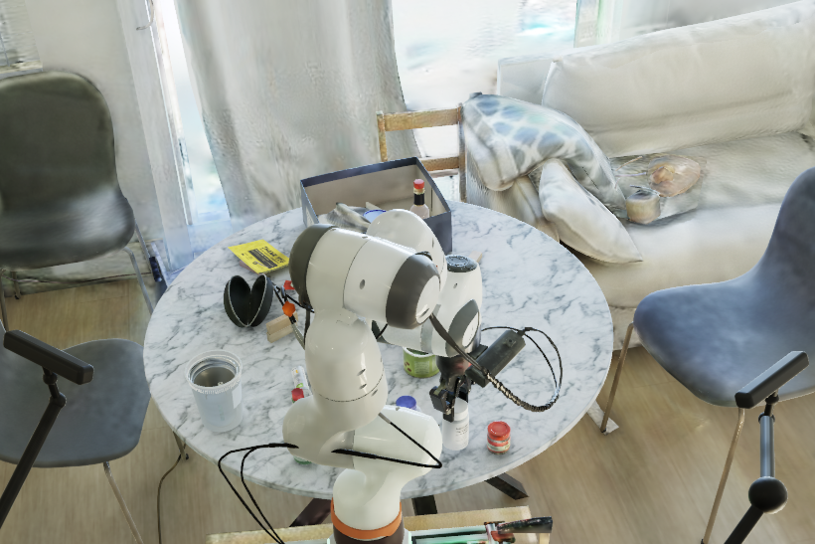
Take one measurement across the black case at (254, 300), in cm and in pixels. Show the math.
Physical size ≈ 11.0 cm
Edge pixels: (223, 301), (272, 300)
Size in the image = √((272 − 223)² + (301 − 300)²) = 49 px
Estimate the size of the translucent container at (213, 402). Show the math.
Physical size ≈ 16.7 cm
Edge pixels: (213, 350), (213, 431)
Size in the image = 431 − 350 = 81 px
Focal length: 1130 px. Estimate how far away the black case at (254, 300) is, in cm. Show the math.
Depth = focal length × physical size / size in the image = 1130 × 11.0 / 49 = 253.7 cm
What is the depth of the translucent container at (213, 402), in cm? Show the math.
Depth = focal length × physical size / size in the image = 1130 × 16.7 / 81 = 233.0 cm
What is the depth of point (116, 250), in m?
3.417
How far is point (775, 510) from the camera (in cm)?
168.1
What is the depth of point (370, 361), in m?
1.579
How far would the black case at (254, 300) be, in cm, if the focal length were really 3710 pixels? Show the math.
Depth = focal length × physical size / size in the image = 3710 × 11.0 / 49 = 832.9 cm
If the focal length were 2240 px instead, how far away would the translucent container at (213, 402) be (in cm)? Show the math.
Depth = focal length × physical size / size in the image = 2240 × 16.7 / 81 = 461.8 cm
